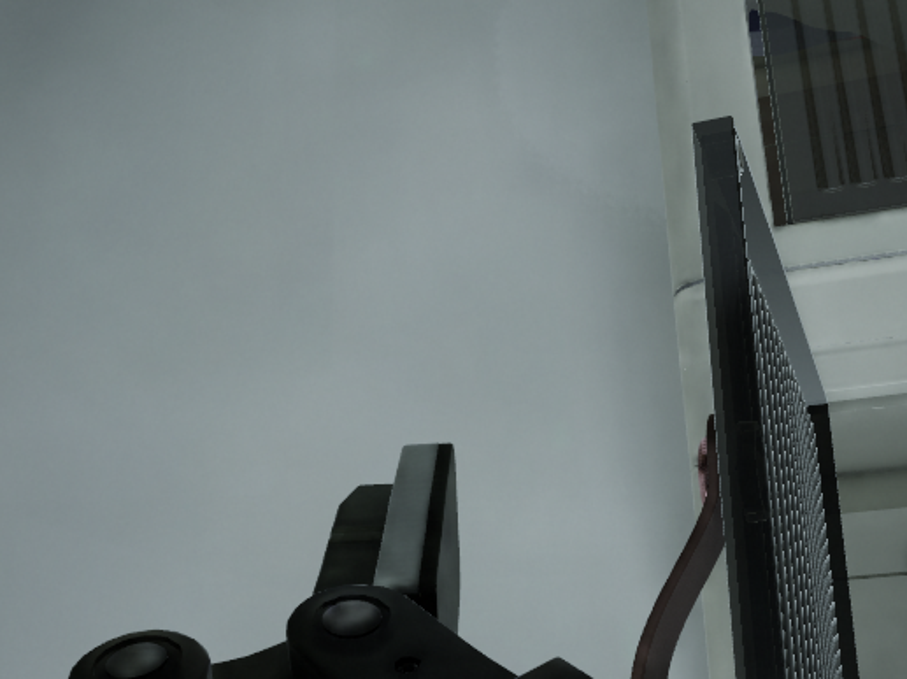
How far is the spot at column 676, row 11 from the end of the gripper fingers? Around 0.319 meters, I'd say.
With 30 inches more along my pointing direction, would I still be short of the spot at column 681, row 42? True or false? false
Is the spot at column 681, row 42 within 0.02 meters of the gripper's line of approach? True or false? false
